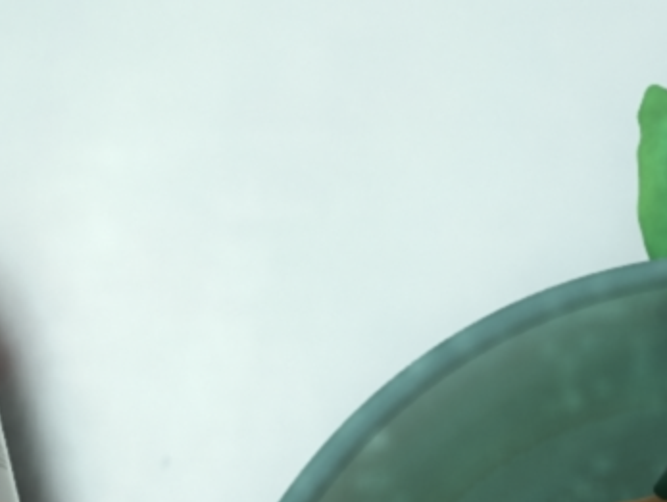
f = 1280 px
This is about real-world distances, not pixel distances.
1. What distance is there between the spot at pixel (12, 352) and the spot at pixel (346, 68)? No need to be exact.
0.11 m
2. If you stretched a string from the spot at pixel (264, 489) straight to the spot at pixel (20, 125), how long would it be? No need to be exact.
0.11 m
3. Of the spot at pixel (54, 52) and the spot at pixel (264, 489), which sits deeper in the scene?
the spot at pixel (54, 52)
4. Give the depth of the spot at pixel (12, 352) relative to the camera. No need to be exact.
0.30 m
